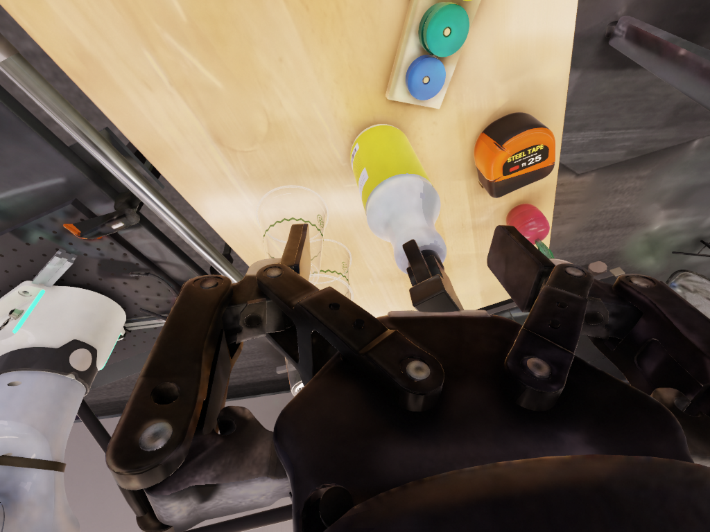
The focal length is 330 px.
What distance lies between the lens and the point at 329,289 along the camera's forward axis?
0.295ft

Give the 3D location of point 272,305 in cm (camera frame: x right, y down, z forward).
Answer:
(-2.6, 1.2, 10.2)

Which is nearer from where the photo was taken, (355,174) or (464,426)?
(464,426)

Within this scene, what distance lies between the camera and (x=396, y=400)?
6.7cm

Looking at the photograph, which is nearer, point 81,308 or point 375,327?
point 375,327

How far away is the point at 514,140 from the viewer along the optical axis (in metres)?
0.342

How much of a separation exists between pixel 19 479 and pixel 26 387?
0.111 m

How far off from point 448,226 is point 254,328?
42.4 centimetres

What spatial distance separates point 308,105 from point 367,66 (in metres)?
0.069

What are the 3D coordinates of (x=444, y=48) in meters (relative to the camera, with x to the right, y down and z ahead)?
(0.078, -0.191, 0.286)

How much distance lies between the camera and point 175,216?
0.436 meters

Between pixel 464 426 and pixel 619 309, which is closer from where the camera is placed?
pixel 464 426

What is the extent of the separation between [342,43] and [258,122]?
111 mm

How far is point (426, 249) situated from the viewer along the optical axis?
0.245 m

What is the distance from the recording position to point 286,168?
1.246 ft

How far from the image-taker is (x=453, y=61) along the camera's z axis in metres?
0.313

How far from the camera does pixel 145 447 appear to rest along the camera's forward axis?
0.056 metres
